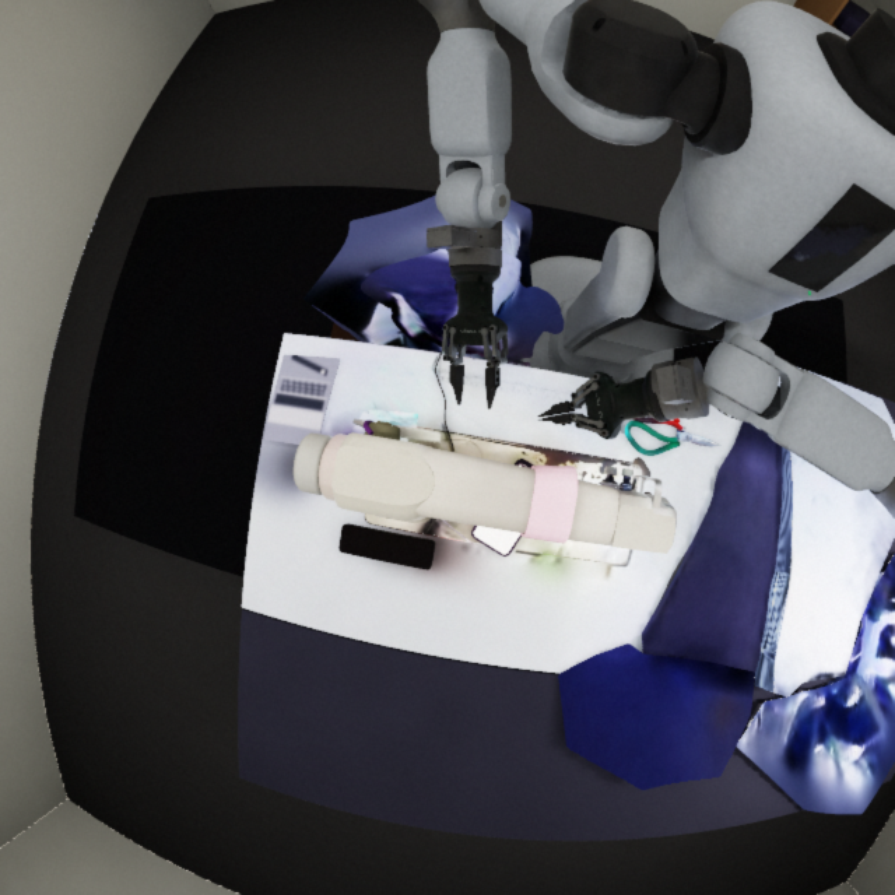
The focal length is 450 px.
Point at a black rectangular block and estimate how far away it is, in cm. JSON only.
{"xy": [418, 548], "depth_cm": 74.9}
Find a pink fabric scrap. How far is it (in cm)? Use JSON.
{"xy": [553, 519], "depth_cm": 50.8}
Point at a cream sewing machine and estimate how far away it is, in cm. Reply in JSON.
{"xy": [627, 523], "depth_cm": 50.5}
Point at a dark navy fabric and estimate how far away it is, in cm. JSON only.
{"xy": [694, 607], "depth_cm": 72.6}
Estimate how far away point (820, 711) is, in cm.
67.3
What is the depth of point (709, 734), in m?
0.67
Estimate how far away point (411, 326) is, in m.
0.80
